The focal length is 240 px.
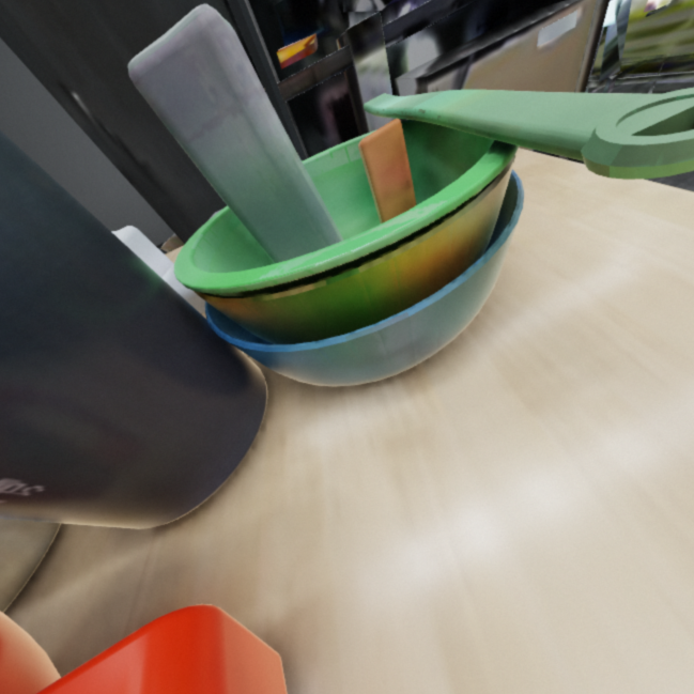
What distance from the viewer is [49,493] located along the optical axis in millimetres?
67

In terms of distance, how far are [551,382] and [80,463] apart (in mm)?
146

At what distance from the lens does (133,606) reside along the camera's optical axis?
0.083 m

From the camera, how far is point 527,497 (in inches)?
2.41

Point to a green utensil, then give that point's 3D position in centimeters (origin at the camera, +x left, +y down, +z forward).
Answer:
(556, 123), at (-4.4, -4.5, 5.2)

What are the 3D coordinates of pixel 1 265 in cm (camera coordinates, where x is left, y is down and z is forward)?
(6.8, -1.5, 5.7)

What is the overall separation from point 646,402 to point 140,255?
375 mm

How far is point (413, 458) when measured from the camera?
8.0cm

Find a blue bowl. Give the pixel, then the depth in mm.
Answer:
(376, 348), 77 mm

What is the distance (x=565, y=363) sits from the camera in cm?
8.2

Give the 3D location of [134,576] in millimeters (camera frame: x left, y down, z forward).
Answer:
(80, 90, 91)

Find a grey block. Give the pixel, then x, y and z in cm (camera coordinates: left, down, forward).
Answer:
(276,201), at (2.8, -6.0, 11.4)

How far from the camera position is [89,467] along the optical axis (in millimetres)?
69

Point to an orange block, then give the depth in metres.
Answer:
(391, 156), 0.115 metres

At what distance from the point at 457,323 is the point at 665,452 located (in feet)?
0.218

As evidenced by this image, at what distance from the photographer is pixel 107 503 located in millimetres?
77

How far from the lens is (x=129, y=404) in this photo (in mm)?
72

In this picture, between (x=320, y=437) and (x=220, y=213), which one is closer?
(x=320, y=437)

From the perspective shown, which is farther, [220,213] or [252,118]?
[220,213]

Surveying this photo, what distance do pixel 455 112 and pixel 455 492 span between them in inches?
4.77

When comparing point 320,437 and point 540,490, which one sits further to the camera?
point 320,437
